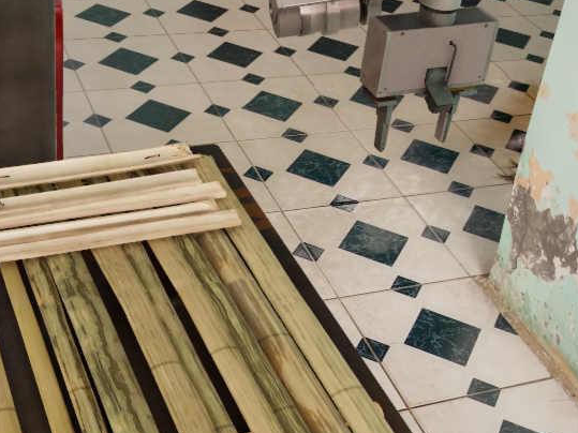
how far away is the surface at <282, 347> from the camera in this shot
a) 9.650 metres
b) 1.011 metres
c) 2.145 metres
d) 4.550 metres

b) 1.011 metres

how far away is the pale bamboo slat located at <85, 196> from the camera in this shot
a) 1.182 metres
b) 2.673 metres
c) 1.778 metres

a) 1.182 metres

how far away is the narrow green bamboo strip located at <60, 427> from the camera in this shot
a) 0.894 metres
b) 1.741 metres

a) 0.894 metres

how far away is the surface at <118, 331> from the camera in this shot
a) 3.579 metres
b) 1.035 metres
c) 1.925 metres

b) 1.035 metres

